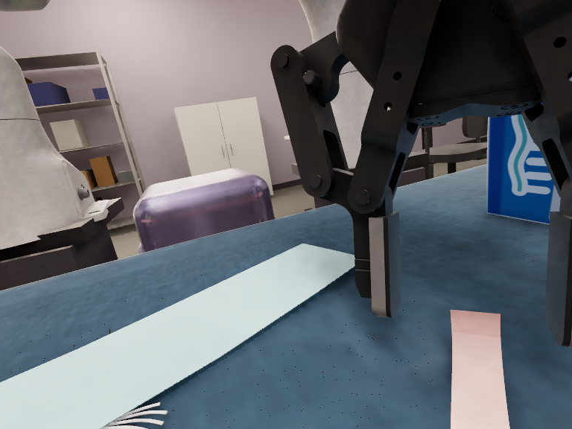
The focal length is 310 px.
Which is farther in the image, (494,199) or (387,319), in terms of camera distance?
(494,199)

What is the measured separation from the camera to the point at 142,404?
121 mm

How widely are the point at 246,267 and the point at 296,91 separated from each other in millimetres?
144

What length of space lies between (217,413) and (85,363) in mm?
80

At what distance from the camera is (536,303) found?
0.14 metres

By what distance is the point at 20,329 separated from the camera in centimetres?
19.4

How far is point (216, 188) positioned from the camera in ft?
1.52

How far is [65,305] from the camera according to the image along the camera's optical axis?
0.708ft

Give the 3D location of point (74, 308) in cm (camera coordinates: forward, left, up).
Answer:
(20.9, 14.3, -6.4)

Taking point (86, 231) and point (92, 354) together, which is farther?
point (86, 231)

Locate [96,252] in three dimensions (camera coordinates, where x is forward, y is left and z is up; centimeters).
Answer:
(44.1, 27.1, -5.4)

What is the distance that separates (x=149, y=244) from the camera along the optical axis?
1.453 ft

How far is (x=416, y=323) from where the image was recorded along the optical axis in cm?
13.8

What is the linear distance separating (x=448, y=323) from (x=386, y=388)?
0.153 ft

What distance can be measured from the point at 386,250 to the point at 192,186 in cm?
40.8

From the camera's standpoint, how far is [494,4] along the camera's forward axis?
0.274ft

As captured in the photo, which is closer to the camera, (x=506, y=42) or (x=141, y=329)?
(x=506, y=42)

